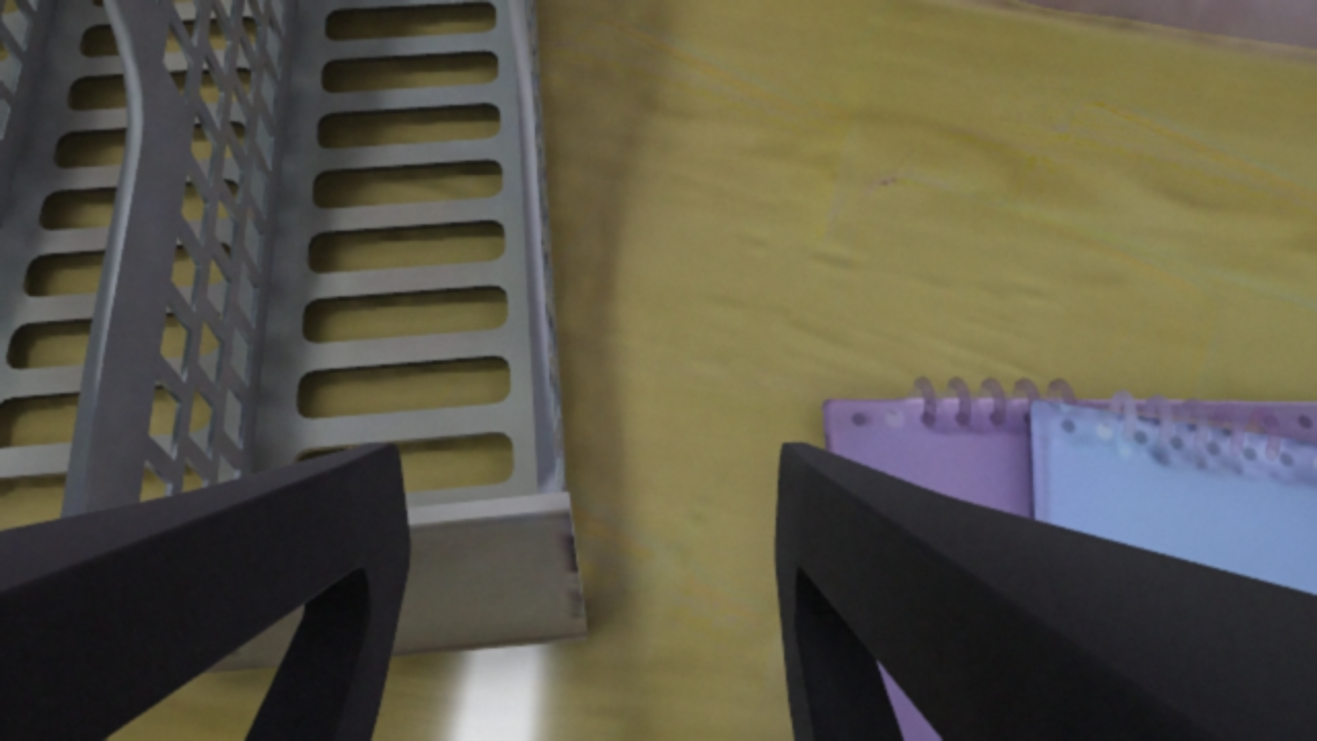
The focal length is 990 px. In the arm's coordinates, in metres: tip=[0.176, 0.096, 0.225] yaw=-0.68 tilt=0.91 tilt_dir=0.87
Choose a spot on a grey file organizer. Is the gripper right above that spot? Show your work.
Grey file organizer: at (527, 595)
Spot straight below the gripper: (615, 723)
Offset right in the picture ≈ -0.018 m
Offset up in the picture ≈ 0.019 m
Picture right, in the arm's axes = (cos(yaw), sin(yaw)) = (cos(-0.68), sin(-0.68)) = (0.778, -0.629)
Picture up, in the arm's axes = (-sin(yaw), cos(yaw)) = (0.629, 0.778)
Move = offset right * picture right + offset up * picture up = -0.018 * (0.778, -0.629) + 0.019 * (0.629, 0.778) = (-0.002, 0.026) m
Target = tip + move = (0.176, 0.096) + (-0.002, 0.026) = (0.174, 0.122) m
Length of the move = sqrt((-0.002)^2 + 0.026^2) = 0.026 m
Lined up (within 0.02 m)? 0.026 >= 0.02, so no
